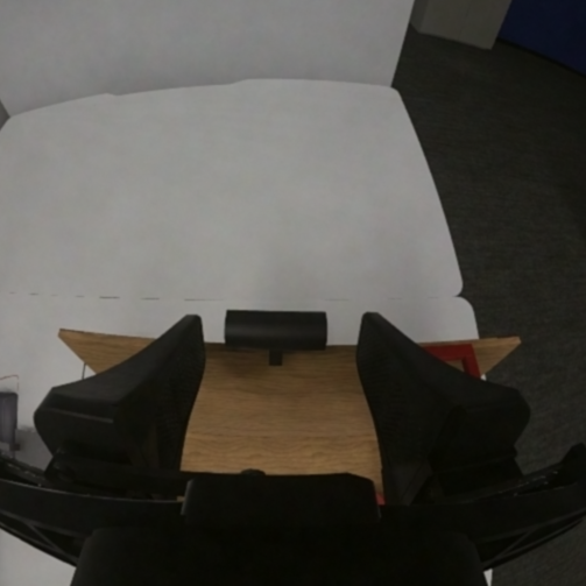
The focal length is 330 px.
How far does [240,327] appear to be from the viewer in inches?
4.72

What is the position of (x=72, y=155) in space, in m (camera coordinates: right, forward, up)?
(-0.511, 0.599, 0.307)

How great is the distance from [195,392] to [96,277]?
0.48 metres

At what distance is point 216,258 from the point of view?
0.52 m

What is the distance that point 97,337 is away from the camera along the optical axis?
0.14m

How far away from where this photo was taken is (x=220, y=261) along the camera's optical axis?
1.683ft

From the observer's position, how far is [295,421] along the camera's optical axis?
241 millimetres

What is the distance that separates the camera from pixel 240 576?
0.88 inches

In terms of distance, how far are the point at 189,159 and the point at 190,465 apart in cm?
54.2

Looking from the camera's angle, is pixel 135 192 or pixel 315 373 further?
pixel 135 192

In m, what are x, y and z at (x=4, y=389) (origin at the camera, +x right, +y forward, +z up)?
(-0.492, 0.400, -0.179)

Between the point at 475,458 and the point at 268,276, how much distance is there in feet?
1.50

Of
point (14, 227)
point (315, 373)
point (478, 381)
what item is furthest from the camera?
point (14, 227)

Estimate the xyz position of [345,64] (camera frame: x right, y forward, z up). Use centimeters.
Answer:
(13.5, 68.5, 56.9)

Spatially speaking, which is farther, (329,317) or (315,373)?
(329,317)

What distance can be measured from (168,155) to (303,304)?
413 millimetres

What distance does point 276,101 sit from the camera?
0.68 metres

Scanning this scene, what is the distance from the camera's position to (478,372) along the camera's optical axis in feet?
0.45

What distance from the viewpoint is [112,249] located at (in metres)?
0.51

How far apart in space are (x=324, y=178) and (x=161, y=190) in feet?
1.01

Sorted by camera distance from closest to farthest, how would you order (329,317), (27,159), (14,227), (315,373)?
(315,373) < (329,317) < (14,227) < (27,159)

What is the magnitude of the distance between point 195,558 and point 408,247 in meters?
0.57

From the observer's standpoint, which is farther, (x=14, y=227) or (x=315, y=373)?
(x=14, y=227)
